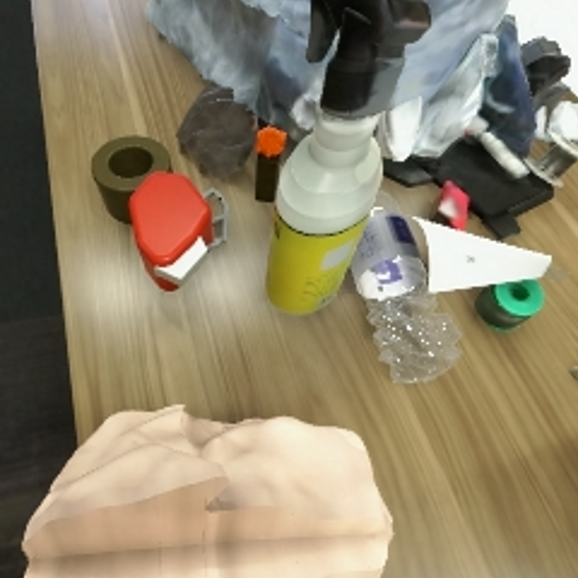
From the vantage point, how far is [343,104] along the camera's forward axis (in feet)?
0.794

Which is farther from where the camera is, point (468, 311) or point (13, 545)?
point (13, 545)

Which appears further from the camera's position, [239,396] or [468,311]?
[468,311]

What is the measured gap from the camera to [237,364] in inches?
13.63

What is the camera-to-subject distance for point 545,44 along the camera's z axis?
1.724 ft

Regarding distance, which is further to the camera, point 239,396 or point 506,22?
point 506,22

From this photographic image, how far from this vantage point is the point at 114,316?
35.9 cm

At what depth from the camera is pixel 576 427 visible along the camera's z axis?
354 millimetres

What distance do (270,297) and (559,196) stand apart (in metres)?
0.374

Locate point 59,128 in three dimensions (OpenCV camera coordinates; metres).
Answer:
(-0.294, -0.178, 0.500)

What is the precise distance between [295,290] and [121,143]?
24.6 cm

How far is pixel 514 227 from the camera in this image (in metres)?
0.475

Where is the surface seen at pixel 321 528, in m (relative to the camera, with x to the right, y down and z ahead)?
(0.015, 0.138, 0.197)

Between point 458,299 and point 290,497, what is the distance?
0.296 m

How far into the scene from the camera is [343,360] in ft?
1.192

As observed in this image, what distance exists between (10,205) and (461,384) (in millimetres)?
1492

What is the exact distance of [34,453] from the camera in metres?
0.847
